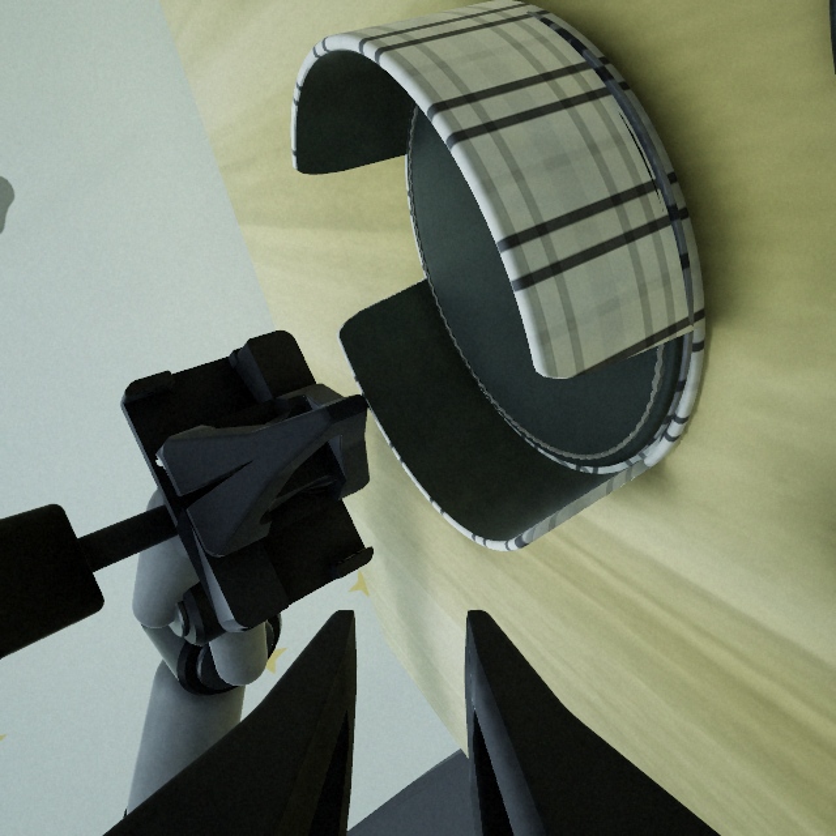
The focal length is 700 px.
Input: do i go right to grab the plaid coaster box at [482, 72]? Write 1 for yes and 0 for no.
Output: 1
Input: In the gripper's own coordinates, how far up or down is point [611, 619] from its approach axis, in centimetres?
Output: down by 6 centimetres
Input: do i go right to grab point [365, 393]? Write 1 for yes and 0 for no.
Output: 0
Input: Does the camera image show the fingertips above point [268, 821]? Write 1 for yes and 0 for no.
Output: 1
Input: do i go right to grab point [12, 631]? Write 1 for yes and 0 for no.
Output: 0
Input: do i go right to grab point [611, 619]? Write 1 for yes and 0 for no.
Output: 1
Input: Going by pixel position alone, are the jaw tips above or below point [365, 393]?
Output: below
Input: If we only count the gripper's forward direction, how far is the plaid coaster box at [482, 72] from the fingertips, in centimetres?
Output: 4 centimetres
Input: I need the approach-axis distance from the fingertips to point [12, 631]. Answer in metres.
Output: 0.08 metres
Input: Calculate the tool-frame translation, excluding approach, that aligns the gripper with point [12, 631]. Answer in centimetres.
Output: left by 12 centimetres, then down by 7 centimetres
